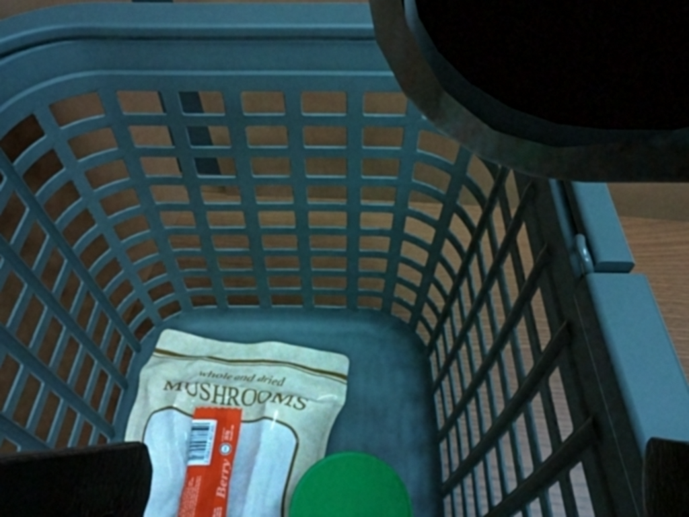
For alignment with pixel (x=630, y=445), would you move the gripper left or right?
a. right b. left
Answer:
a.
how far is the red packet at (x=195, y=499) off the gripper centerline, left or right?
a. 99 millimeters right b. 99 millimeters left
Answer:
b.
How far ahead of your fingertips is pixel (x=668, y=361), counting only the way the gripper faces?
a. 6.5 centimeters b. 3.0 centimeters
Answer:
a.
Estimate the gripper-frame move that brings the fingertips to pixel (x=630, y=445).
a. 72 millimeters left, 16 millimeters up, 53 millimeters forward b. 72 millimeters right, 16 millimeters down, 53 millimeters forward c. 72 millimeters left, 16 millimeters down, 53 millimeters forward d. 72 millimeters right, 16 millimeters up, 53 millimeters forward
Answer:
b.
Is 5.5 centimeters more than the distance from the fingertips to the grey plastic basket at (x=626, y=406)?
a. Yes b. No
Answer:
b.
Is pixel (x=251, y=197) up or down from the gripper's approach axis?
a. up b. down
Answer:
a.
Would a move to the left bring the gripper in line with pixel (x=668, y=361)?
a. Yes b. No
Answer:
b.
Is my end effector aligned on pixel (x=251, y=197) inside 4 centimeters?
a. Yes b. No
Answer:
b.
